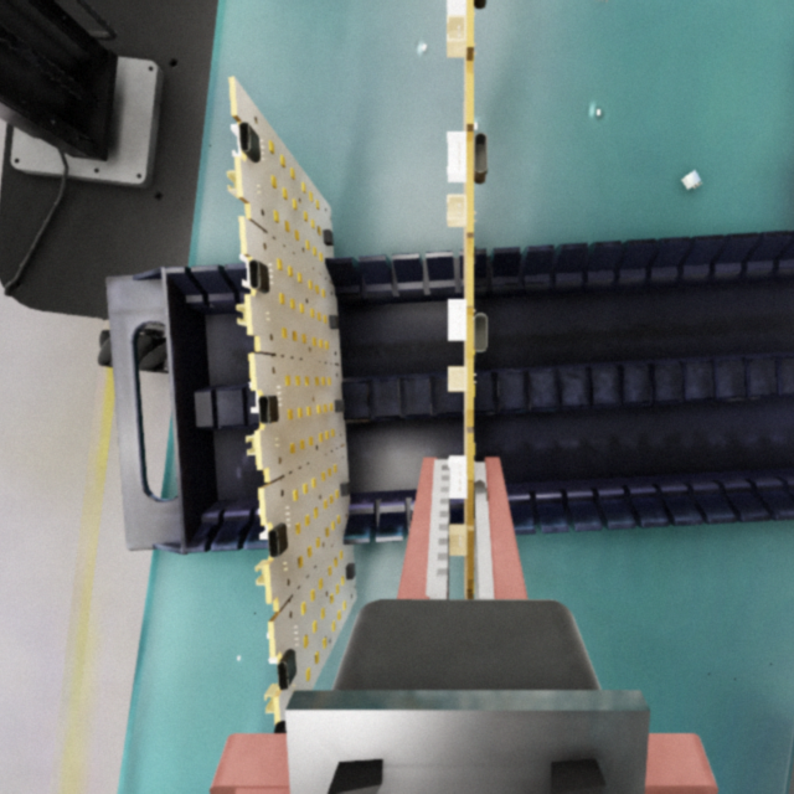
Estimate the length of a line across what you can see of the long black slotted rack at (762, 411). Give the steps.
Real size ≈ 13.7 cm
Edges: (765, 232), (780, 520)
Apparent size = √((780 - 765)² + (520 - 232)²) = 288 px
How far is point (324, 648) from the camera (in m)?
0.200
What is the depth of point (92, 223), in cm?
71.5
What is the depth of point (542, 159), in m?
0.270
